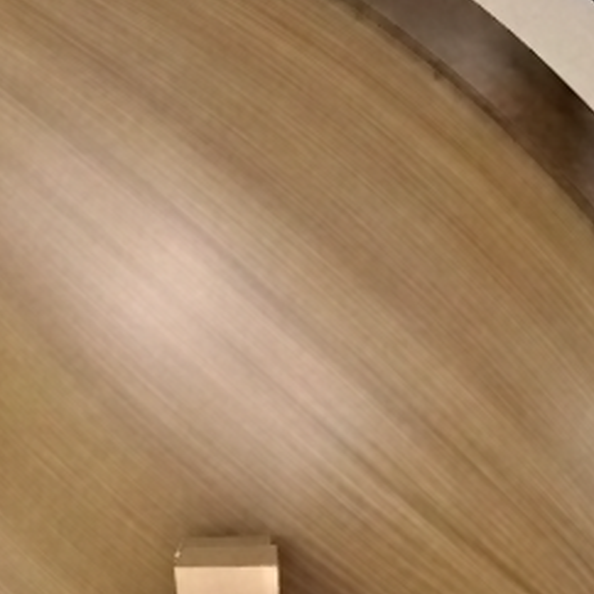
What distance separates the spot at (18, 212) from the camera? 16.4 cm
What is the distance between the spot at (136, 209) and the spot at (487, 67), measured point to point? 13.9 cm
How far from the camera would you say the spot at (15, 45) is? 17.1 cm
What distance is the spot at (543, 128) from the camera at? 17.9 cm
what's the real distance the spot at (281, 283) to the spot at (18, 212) 9.6 cm
